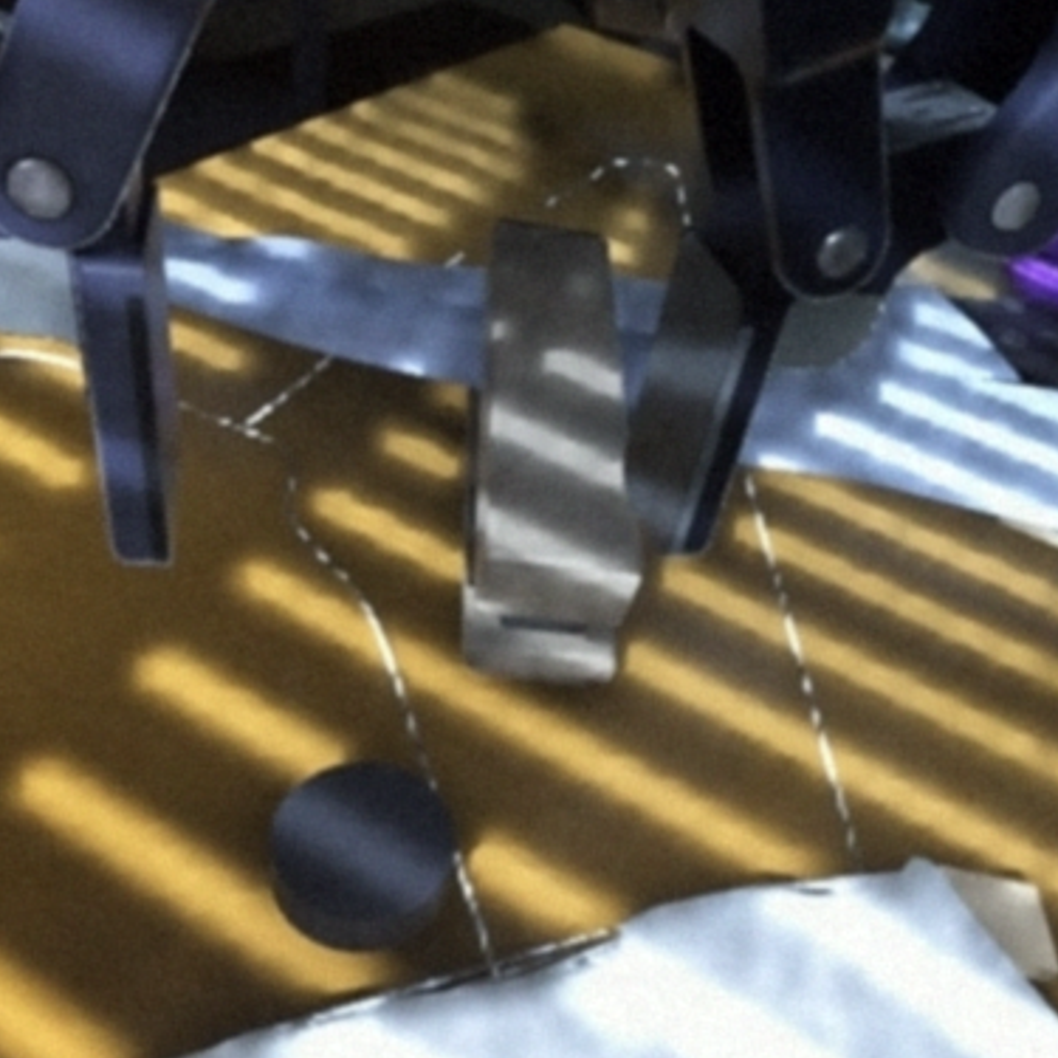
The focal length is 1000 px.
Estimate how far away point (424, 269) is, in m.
0.323
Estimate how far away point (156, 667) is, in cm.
20.0
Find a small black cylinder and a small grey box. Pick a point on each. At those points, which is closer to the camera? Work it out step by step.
Small black cylinder: pixel (359, 881), depth ≈ 16.2 cm
Small grey box: pixel (520, 557), depth ≈ 18.9 cm
Depths: 16.2 < 18.9
Closer: small black cylinder
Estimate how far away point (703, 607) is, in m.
0.244
